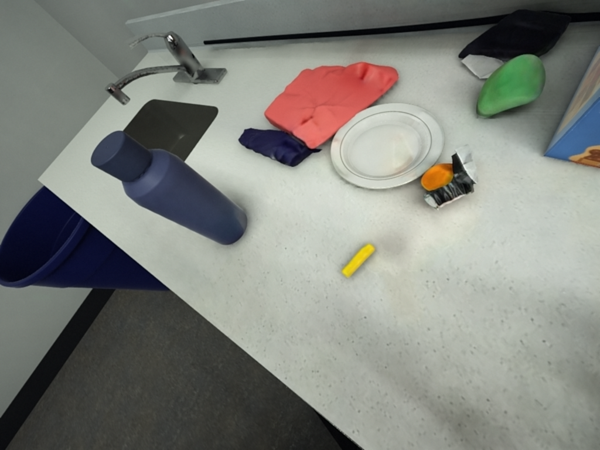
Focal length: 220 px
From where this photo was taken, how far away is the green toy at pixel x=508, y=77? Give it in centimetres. About 26.8 cm from the camera.
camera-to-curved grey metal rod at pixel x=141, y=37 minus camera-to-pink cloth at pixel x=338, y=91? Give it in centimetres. I'd say 11.1 cm.
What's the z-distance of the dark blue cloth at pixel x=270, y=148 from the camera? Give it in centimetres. 39.9 cm, roughly.
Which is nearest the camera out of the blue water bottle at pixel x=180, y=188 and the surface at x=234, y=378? Going with the blue water bottle at pixel x=180, y=188.
